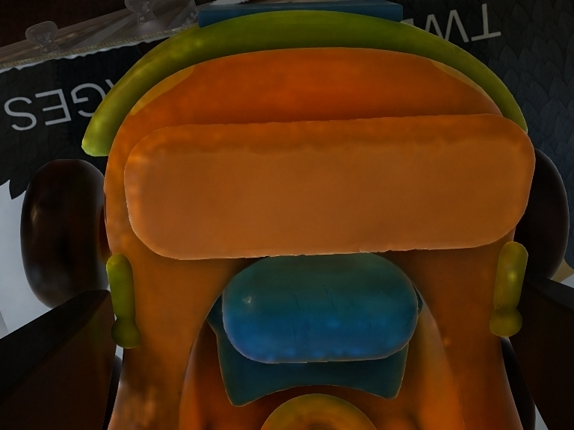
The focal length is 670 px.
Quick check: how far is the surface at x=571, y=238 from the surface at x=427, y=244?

approx. 11.5 cm

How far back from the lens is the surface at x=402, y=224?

approx. 8.0 cm

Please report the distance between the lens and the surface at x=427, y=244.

approx. 8.2 cm

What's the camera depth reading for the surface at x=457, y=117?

approx. 7.6 cm

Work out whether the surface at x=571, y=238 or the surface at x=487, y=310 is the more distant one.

the surface at x=571, y=238

